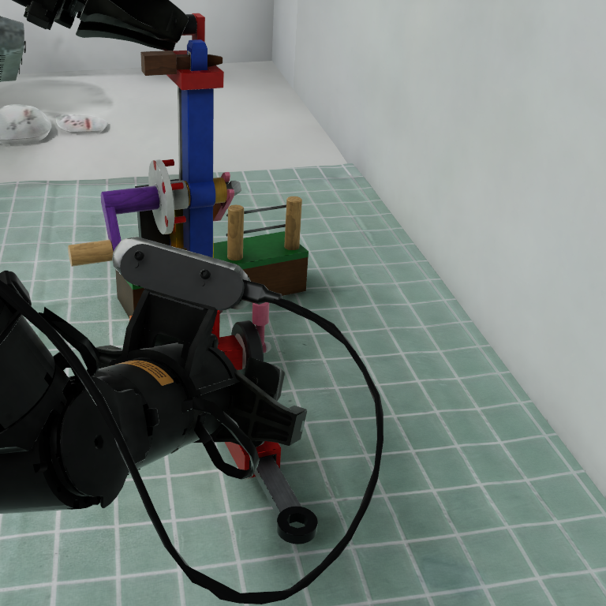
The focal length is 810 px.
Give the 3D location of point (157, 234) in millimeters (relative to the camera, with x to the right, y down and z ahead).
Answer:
(-122, -57, 679)

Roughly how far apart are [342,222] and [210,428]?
60.5 cm

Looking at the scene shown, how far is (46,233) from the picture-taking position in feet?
3.189

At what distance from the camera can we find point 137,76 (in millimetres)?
1682

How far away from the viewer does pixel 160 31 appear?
59.3 centimetres

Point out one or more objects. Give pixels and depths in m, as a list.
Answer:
- dark brown peg (162, 65): 0.580 m
- white wrapper (13, 116): 1.319 m
- white disc (166, 220): 0.614 m
- mast (200, 120): 0.607 m
- grey bar (269, 471): 0.579 m
- crank (99, 253): 0.599 m

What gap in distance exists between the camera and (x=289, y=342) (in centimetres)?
78.9

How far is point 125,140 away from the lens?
1.321 meters

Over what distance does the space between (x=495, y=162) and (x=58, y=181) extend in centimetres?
62.4

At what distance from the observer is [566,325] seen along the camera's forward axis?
662 millimetres

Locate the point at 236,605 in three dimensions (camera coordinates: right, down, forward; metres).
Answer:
(-0.042, 0.190, 0.511)

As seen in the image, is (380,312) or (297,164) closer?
(380,312)

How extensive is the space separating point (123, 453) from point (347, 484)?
342mm

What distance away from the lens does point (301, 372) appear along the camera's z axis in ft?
2.438

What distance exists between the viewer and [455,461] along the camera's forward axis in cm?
64.7

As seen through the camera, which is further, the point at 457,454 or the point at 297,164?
the point at 297,164

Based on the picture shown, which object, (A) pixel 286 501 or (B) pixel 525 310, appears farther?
(B) pixel 525 310

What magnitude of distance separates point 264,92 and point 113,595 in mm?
1271
